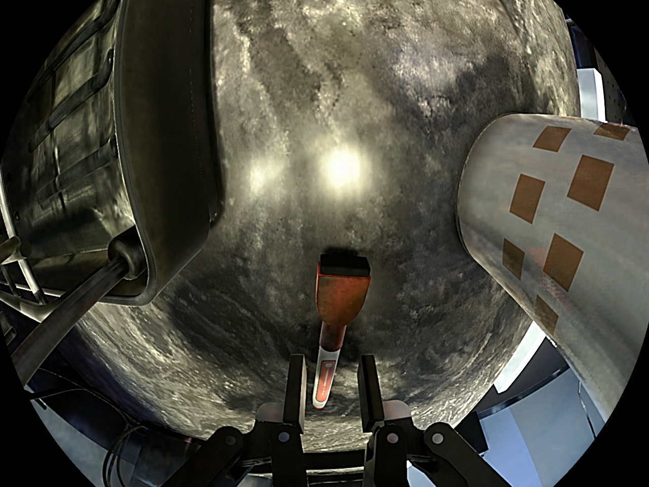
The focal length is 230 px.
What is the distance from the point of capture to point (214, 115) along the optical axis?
0.06m

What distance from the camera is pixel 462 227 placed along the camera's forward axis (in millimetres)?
79

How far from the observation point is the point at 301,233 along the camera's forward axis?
8.4cm

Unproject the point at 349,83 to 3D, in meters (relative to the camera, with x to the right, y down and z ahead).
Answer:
(0.008, -0.051, 0.062)

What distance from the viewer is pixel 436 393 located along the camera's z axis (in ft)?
0.48

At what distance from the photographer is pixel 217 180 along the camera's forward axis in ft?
0.24

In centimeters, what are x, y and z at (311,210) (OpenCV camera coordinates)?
(-0.5, -1.2, 8.0)

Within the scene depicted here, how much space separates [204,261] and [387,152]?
0.08 m

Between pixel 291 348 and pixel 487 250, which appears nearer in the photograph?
pixel 487 250

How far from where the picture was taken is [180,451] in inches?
7.58

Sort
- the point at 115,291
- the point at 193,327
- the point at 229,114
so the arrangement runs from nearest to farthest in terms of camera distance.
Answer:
the point at 115,291 < the point at 229,114 < the point at 193,327

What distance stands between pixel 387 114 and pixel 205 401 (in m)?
0.24

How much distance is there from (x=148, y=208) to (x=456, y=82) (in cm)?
9.9

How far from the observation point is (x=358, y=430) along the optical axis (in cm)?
17.5

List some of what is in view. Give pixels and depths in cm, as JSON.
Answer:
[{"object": "orange marker", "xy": [328, 360], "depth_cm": 10.0}]

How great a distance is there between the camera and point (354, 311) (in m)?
0.09

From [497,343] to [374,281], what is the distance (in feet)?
0.40

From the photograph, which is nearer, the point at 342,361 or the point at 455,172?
the point at 455,172
